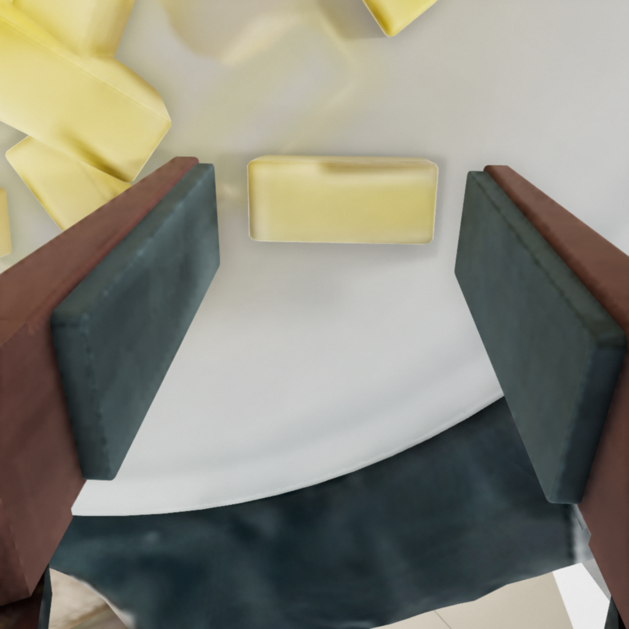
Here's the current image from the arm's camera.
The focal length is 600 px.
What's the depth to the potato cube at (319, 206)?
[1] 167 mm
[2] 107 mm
2
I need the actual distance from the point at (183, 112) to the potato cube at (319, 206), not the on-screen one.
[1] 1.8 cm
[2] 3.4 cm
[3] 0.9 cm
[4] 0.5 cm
2
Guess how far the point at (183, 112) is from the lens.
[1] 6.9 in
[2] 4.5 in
2
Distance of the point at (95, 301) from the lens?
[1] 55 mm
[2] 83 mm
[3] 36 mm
1
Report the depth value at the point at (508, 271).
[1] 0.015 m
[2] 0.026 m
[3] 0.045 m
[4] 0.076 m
4
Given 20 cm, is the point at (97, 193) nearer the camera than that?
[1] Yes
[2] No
1
